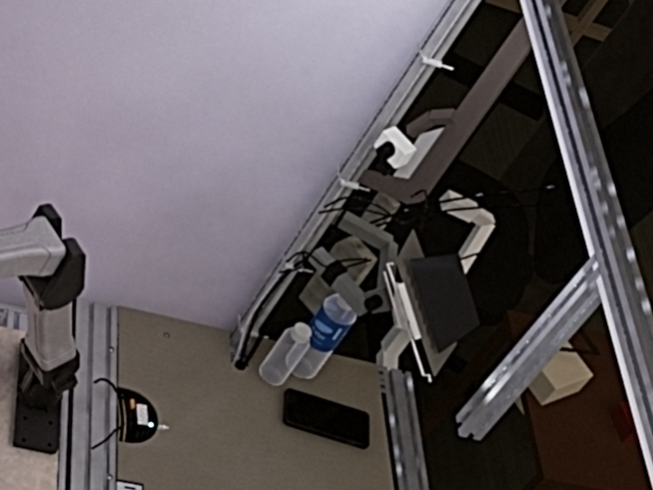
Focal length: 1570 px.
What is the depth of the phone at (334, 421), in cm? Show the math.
Actual size ≈ 16.1 cm
Endpoints: (282, 405), (369, 432)
Size in the image = √((369 − 282)² + (432 − 405)²) = 91 px
Distance from the camera = focal length × actual size ÷ size in the image = 1570 × 16.1 ÷ 91 = 277.8 cm
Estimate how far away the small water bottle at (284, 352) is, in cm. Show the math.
Actual size ≈ 4.8 cm
Endpoints: (274, 345), (298, 361)
Size in the image = √((298 − 274)² + (361 − 345)²) = 29 px
Distance from the camera = focal length × actual size ÷ size in the image = 1570 × 4.8 ÷ 29 = 259.9 cm
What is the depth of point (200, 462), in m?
2.482
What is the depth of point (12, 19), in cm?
217.7
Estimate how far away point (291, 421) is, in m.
2.614
